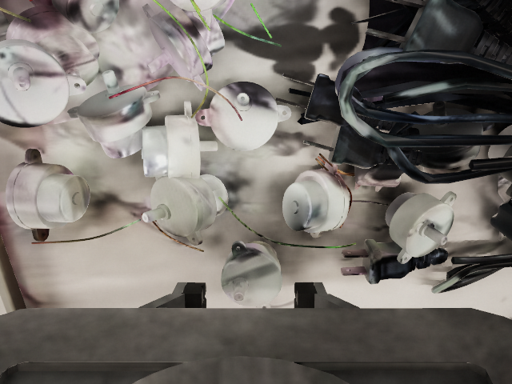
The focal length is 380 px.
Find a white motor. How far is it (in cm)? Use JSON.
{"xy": [250, 276], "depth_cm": 21.3}
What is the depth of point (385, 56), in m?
0.140
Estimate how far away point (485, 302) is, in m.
0.253
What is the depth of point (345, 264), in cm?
24.4
